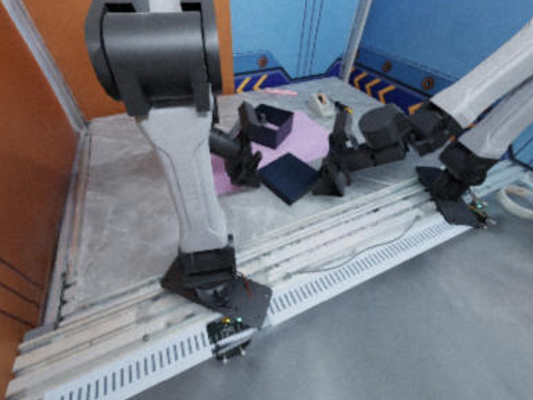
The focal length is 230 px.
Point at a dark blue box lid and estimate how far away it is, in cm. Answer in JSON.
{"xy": [290, 188], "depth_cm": 56.3}
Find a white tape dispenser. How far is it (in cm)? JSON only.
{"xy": [321, 99], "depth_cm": 87.1}
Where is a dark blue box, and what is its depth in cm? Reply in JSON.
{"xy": [285, 127], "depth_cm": 71.4}
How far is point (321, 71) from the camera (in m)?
1.139
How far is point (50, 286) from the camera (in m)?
0.465
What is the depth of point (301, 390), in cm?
32.7
